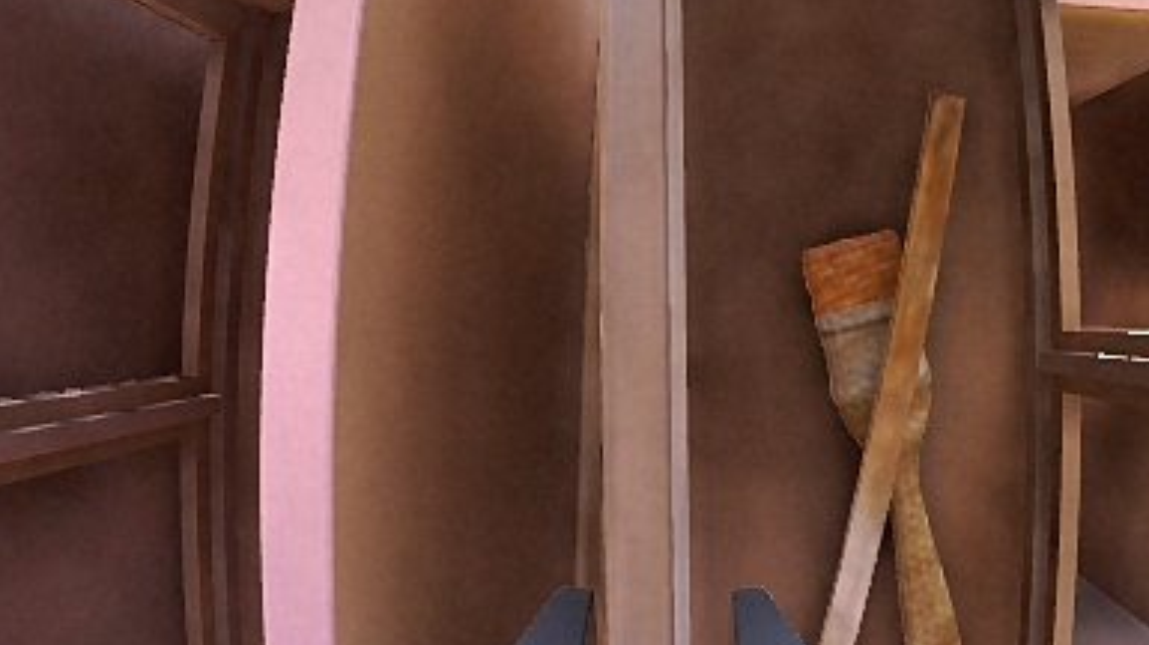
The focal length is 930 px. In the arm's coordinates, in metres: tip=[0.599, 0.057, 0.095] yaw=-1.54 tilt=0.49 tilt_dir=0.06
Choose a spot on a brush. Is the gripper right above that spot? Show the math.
Brush: at (846, 270)
Spot straight below the gripper: (682, 438)
Gap right in the image ≈ 0.048 m
Gap up in the image ≈ 0.050 m
Image right, in the arm's axes = (cos(yaw), sin(yaw)) = (cos(-1.54), sin(-1.54)) = (0.031, -1.000)
Image up, in the arm's axes = (-sin(yaw), cos(yaw)) = (1.000, 0.031)
Move = gap right · image right + gap up · image up = 0.048 · (0.031, -1.000) + 0.050 · (1.000, 0.031) = (0.051, -0.046) m
New position = tip + move = (0.599, 0.057) + (0.051, -0.046) = (0.650, 0.011) m
Distance to move = √(0.051² + (-0.046)²) = 0.069 m
Lined up (within 0.02 m)? 0.069 ≥ 0.02, so no
